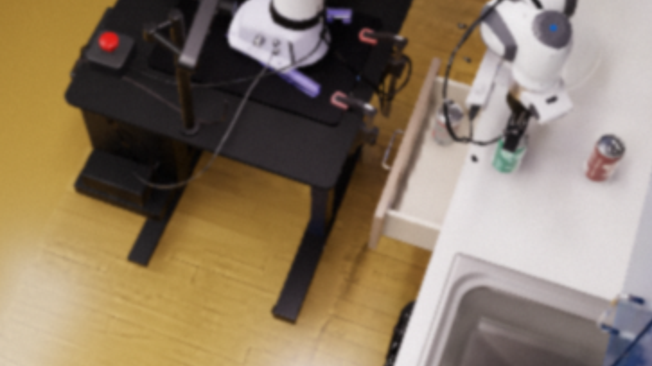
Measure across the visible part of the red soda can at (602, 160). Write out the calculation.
Actual size ≈ 10.6 cm
Endpoints: (591, 181), (616, 136)
Size in the image = √((616 − 591)² + (181 − 136)²) = 51 px
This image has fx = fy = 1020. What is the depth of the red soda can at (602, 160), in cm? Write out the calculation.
Depth = focal length × actual size ÷ size in the image = 1020 × 10.6 ÷ 51 = 212.0 cm
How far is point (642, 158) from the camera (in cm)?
211.6
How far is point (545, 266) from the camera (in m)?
2.021
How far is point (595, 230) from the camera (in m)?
2.050
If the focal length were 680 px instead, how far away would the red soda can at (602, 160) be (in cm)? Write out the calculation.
Depth = focal length × actual size ÷ size in the image = 680 × 10.6 ÷ 51 = 141.3 cm
